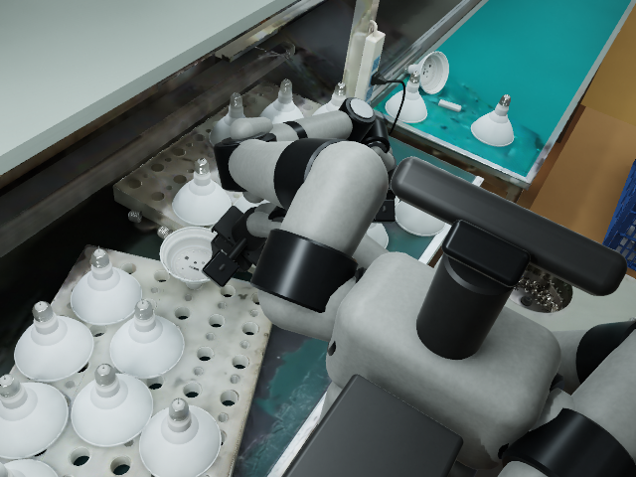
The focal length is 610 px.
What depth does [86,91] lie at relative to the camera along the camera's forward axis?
2.126 feet

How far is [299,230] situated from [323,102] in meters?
1.129

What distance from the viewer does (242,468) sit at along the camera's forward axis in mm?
936

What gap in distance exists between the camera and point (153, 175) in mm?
1304

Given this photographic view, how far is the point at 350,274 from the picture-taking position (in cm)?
59.6

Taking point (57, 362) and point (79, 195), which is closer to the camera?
point (57, 362)

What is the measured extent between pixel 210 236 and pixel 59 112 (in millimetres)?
497

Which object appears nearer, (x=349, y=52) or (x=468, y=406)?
(x=468, y=406)

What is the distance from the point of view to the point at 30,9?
2.460ft

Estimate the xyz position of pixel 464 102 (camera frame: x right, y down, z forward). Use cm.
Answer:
(42.7, -39.5, 176.9)

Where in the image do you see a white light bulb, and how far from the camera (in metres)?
(191, 450), 0.864 metres

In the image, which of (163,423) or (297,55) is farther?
(297,55)

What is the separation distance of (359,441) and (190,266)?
2.109ft

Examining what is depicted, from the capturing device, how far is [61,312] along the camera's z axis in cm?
103.7

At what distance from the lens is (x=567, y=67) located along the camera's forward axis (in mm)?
2000

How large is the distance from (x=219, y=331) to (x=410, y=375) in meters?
0.583

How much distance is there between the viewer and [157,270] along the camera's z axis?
1.128m

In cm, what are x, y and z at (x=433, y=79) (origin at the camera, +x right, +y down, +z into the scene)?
(34.4, -47.1, 180.6)
